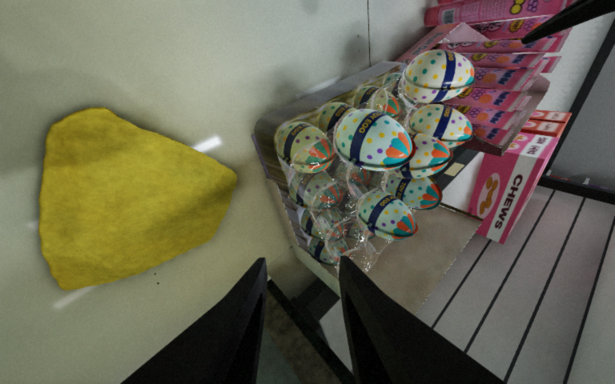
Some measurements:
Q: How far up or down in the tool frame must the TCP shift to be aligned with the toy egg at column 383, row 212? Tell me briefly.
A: Go 0.046 m down.
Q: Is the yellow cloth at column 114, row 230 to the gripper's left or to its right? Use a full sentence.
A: To reach the yellow cloth at column 114, row 230, the hand has to go left.
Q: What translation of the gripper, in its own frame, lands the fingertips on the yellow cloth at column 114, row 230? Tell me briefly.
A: It's 0.144 m left, 0.026 m down and 0.068 m forward.
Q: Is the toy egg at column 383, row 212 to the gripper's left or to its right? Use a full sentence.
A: To reach the toy egg at column 383, row 212, the hand has to go right.
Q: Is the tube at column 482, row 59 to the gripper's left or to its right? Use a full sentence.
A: To reach the tube at column 482, row 59, the hand has to go right.
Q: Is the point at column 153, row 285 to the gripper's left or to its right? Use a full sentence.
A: To reach the point at column 153, row 285, the hand has to go left.
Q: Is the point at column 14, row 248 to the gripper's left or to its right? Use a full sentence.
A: To reach the point at column 14, row 248, the hand has to go left.
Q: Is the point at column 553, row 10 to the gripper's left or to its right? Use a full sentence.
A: To reach the point at column 553, row 10, the hand has to go right.
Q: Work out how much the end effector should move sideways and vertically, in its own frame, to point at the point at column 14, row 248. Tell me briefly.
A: You'd move 0.197 m left and 0.026 m down.
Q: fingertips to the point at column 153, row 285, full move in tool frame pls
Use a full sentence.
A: The gripper should go 0.150 m left, 0.108 m down and 0.087 m forward.
